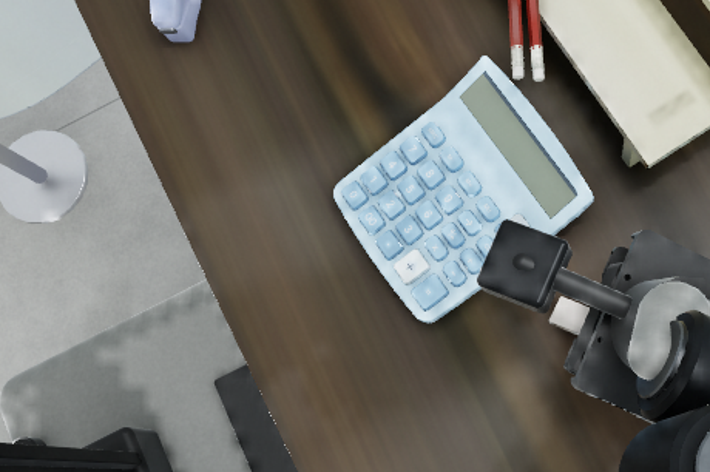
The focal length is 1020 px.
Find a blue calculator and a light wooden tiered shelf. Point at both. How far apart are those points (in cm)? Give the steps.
Blue calculator: pixel (405, 204), depth ~ 71.9 cm
Light wooden tiered shelf: pixel (627, 17), depth ~ 67.2 cm
Gap across the image ~ 18.9 cm
Depth gap = 71.9 - 67.2 = 4.7 cm
Total distance = sqrt(gap across the image**2 + depth gap**2) = sqrt(18.9**2 + 4.7**2) = 19.5 cm
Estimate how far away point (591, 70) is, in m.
0.668
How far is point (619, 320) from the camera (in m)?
0.580
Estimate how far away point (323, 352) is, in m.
0.723
